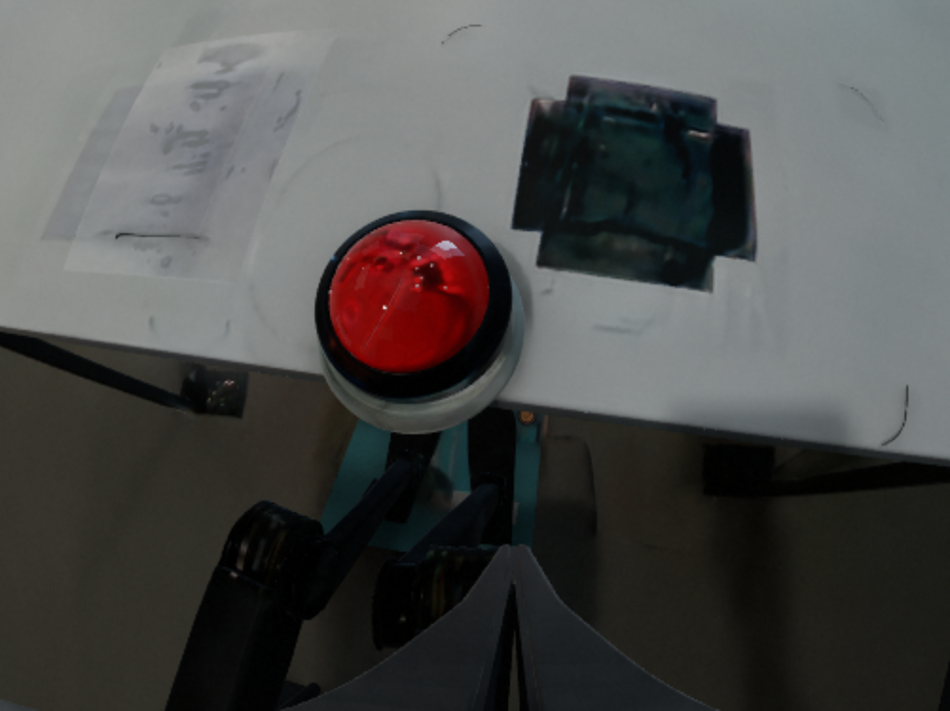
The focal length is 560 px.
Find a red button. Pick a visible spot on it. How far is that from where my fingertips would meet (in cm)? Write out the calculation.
Where the fingertips would meet: at (513, 556), depth: about 12.1 cm
Red button: at (425, 300), depth: about 24.2 cm
Forward = object depth - fingertip depth = 24.2 - 12.1 = 12.1 cm
Right of the fingertips: about -4.1 cm
Down from the fingertips: about -7.7 cm
Total distance = sqrt(forward^2 + right^2 + down^2) = sqrt(12.1^2 + (-4.1)^2 + (-7.7)^2) = 14.9 cm
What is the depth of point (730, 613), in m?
0.96
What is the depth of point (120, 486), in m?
1.01
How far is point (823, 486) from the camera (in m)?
0.75
